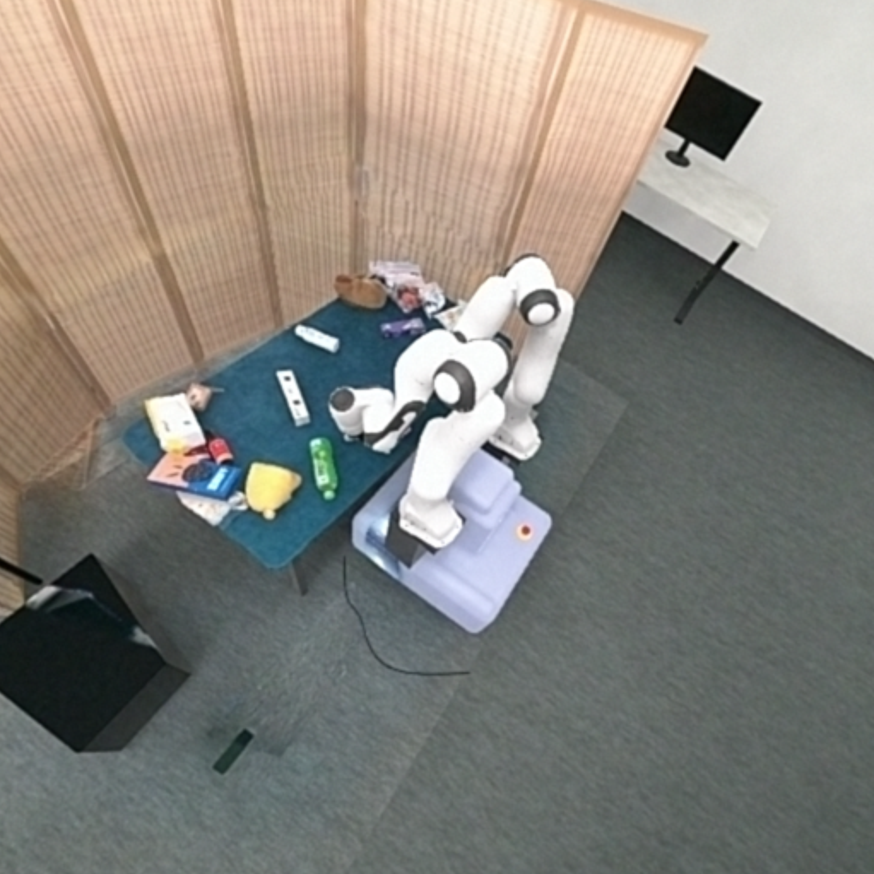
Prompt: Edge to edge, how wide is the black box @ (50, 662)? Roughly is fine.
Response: 0.6m

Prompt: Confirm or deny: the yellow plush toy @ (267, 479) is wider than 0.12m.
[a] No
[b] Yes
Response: b

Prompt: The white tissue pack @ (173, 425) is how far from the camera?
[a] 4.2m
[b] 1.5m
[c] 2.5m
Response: b

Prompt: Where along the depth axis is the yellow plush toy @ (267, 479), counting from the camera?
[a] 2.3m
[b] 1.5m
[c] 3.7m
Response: b

